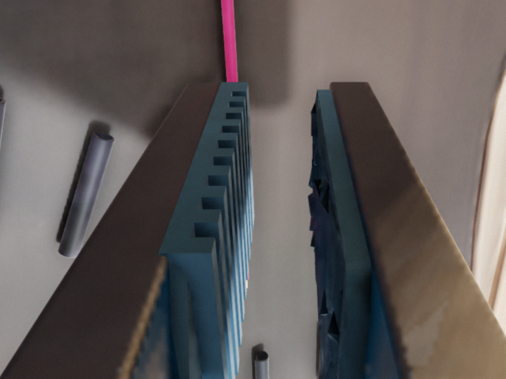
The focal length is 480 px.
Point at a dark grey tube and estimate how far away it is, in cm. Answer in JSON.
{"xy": [262, 368], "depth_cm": 12.6}
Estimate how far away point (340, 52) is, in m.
0.099
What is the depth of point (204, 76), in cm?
8.6
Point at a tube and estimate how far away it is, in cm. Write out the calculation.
Pixel: (103, 151)
Edges: (67, 257), (104, 133)
Span in the image = sqrt((104 - 67)^2 + (257 - 133)^2) = 129 px
Actual span: about 2.3 cm
Distance = focal length * actual span / span in the image = 480 * 2.3 / 129 = 8.6 cm
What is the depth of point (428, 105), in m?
0.120
